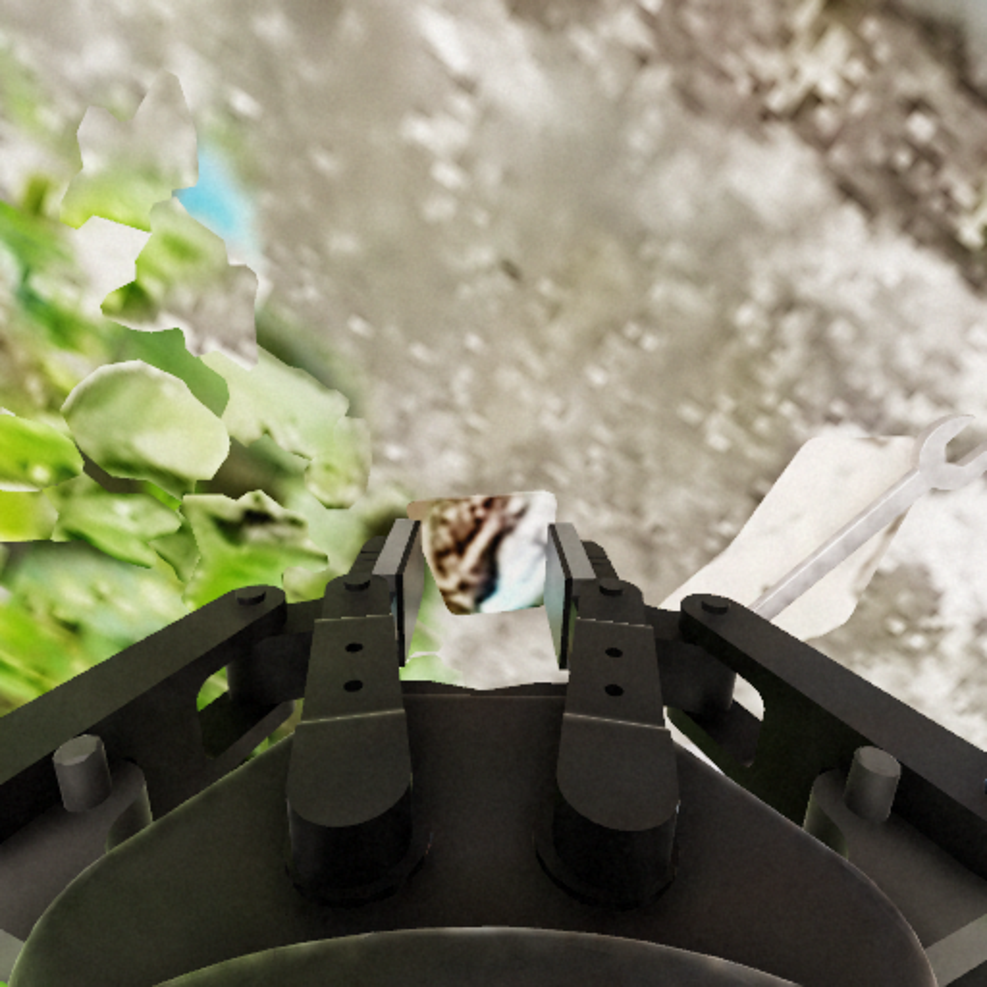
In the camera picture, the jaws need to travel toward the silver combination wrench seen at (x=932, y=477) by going up.
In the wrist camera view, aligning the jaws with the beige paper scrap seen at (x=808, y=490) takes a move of 4 in right and 0 in up.
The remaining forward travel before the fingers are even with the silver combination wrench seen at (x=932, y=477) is 1 in.
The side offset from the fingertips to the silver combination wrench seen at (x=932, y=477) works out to 5 in right.
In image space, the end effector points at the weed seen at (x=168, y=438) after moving up.
